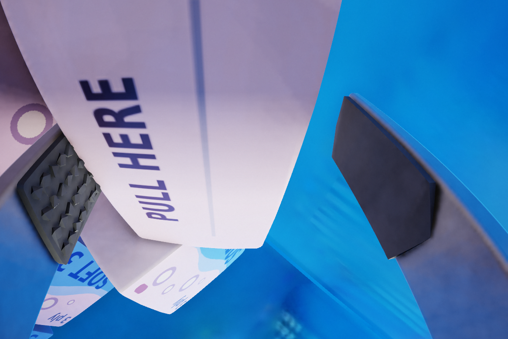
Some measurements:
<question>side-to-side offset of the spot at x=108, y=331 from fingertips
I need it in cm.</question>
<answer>11.7 cm to the left.</answer>
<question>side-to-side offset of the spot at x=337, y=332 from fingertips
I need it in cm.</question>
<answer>11.6 cm to the right.</answer>
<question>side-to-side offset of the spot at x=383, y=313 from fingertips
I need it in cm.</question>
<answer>15.0 cm to the right.</answer>
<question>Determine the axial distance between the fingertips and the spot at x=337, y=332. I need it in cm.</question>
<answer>~1.4 cm.</answer>
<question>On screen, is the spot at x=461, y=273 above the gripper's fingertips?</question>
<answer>No.</answer>
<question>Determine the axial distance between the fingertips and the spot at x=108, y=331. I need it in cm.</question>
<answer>~1.0 cm.</answer>
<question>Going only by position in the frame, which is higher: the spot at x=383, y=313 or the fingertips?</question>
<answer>The fingertips.</answer>
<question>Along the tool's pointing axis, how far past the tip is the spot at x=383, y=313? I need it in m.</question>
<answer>~0.007 m.</answer>
